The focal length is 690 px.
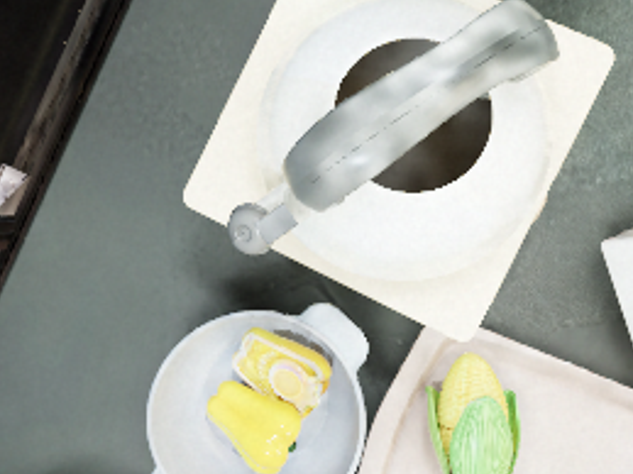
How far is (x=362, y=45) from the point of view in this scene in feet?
0.83

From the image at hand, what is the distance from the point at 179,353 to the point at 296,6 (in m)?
0.20

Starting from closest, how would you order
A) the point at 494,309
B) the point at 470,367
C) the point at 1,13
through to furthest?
the point at 1,13
the point at 470,367
the point at 494,309

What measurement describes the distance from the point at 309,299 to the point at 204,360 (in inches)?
2.99

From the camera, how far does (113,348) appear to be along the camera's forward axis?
443mm

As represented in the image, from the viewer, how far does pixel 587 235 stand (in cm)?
43.4

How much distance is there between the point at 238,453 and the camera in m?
0.44

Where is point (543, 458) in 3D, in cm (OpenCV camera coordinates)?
(12.8, 12.8, 43.5)

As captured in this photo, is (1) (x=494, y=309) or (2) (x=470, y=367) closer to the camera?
(2) (x=470, y=367)

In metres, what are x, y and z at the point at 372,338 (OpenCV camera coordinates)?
(0.030, 0.061, 0.439)

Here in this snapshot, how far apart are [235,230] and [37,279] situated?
241 mm

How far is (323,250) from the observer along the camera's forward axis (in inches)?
11.77

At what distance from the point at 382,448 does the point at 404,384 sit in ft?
0.13

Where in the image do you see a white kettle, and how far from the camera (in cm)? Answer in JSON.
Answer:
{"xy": [409, 118], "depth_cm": 20.4}

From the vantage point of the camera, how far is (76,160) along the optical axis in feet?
1.44

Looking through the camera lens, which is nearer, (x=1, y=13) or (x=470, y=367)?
(x=1, y=13)

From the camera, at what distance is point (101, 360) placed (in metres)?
0.44

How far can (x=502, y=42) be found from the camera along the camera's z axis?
207mm
